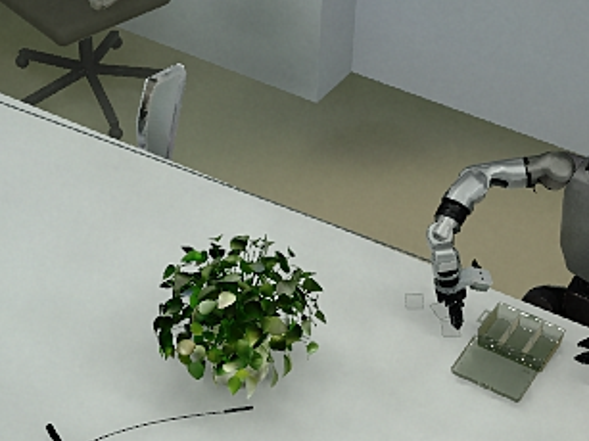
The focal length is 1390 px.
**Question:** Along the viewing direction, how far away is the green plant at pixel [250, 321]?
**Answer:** 2.88m or so.

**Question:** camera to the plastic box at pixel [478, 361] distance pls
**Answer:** It's roughly 2.99m from the lens.

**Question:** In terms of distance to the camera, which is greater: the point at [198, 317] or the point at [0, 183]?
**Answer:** The point at [0, 183] is further away.

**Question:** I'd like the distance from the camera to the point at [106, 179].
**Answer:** It's roughly 3.48m from the lens.

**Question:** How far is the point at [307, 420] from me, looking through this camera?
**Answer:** Estimated at 2.87m.

